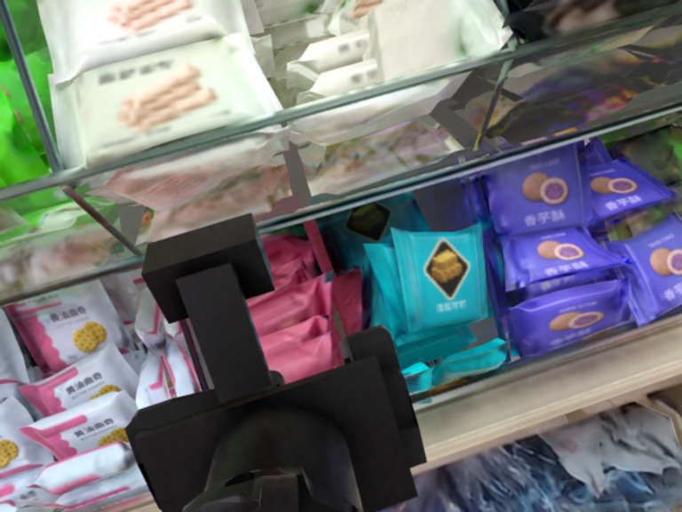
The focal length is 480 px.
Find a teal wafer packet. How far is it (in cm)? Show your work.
Position in the image: (448, 283)
Edges: (436, 232), (444, 325)
Size in the image = sqrt((444 - 436)**2 + (325 - 232)**2) = 93 px
Physical size ~ 5.9 cm
Depth = focal length * physical size / size in the image = 480 * 5.9 / 93 = 30.5 cm
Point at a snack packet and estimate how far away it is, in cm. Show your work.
Position in the image: (197, 83)
Edges: (54, 125), (265, 78)
Size in the image = sqrt((265 - 54)**2 + (125 - 78)**2) = 216 px
Physical size ~ 9.2 cm
Depth = focal length * physical size / size in the image = 480 * 9.2 / 216 = 20.4 cm
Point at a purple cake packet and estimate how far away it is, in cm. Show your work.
Position in the image: (574, 307)
Edges: (510, 334), (631, 293)
Size in the image = sqrt((631 - 510)**2 + (334 - 293)**2) = 128 px
Physical size ~ 8.8 cm
Depth = focal length * physical size / size in the image = 480 * 8.8 / 128 = 33.0 cm
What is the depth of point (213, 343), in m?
0.174
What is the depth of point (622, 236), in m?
0.376
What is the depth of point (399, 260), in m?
0.303
